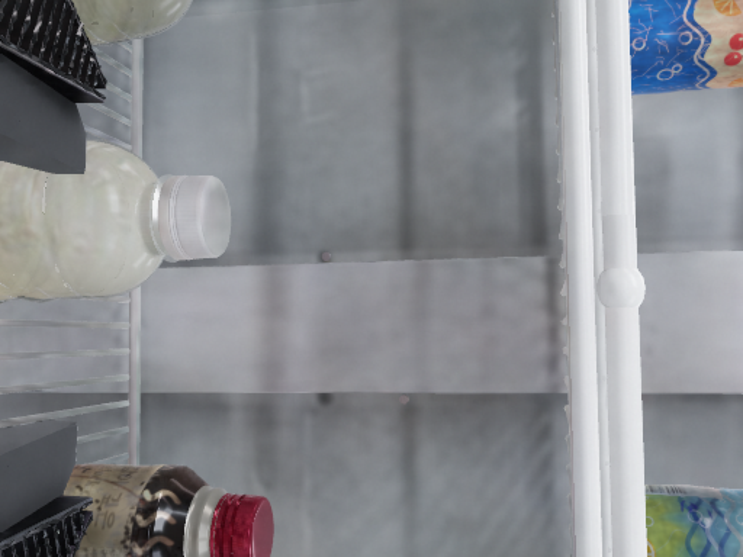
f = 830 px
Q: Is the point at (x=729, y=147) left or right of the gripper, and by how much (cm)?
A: 24.8 centimeters right
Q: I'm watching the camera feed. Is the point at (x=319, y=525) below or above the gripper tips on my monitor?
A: Below
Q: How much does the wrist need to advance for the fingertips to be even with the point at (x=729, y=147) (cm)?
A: Around 34.1 centimeters
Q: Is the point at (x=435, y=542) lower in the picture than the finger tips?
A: Yes
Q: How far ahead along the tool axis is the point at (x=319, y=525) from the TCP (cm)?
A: Around 35.5 centimeters
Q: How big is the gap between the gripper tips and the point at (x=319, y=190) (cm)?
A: Around 37.1 centimeters
